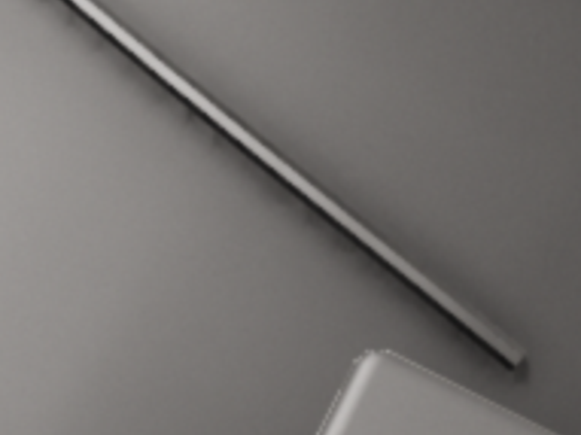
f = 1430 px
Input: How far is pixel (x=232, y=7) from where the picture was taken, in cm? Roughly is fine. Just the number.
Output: 35
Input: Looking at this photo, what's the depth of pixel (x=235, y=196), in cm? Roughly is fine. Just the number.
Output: 33
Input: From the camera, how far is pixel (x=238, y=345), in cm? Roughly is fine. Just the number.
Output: 32
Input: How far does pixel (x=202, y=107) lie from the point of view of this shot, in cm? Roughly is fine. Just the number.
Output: 33
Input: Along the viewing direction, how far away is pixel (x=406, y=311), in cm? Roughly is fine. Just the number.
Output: 32
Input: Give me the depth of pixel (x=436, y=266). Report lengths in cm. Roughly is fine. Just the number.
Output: 33
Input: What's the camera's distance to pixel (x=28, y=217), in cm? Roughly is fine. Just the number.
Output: 33
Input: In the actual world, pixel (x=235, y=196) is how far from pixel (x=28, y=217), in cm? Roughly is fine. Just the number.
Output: 5
